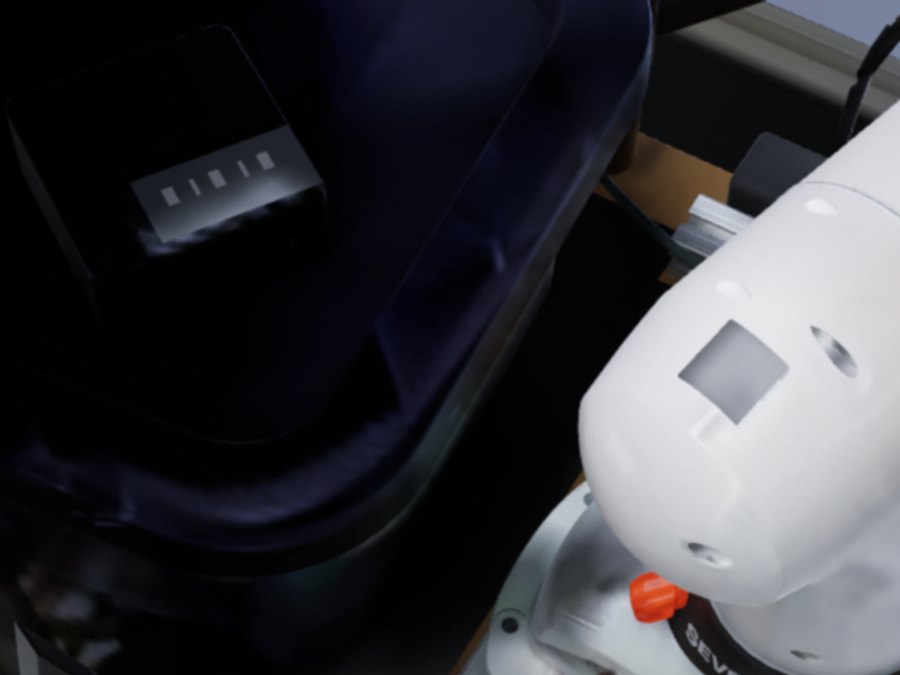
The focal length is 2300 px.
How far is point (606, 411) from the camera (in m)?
0.756
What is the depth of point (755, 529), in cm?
73.7
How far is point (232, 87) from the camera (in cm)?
104.5
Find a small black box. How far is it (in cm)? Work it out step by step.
Position in the image: (169, 144)
Edge pixels: (125, 55), (220, 299)
Span in pixels = √((220 - 125)² + (299 - 55)²) = 262 px
Real span ≈ 12.5 cm
Depth = focal length · real span / span in pixels = 2300 · 12.5 / 262 = 109.7 cm
